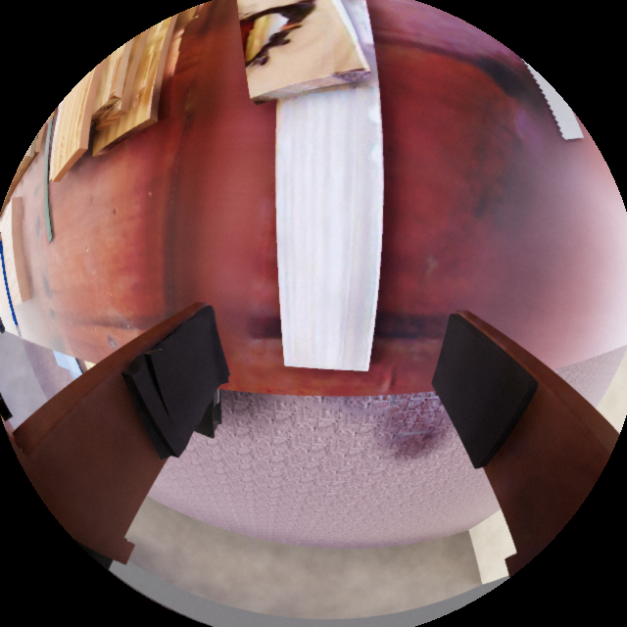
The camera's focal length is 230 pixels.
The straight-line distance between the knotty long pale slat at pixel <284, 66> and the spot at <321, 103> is 2.5 centimetres.
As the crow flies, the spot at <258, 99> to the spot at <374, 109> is 4.9 centimetres.
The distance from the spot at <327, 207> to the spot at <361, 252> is 2.2 centimetres.
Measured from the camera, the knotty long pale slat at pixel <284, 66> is 5.3 centimetres away.
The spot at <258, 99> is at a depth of 6.3 centimetres.
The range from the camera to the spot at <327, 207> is 8.2 centimetres.
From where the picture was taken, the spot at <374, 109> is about 6.4 centimetres away.
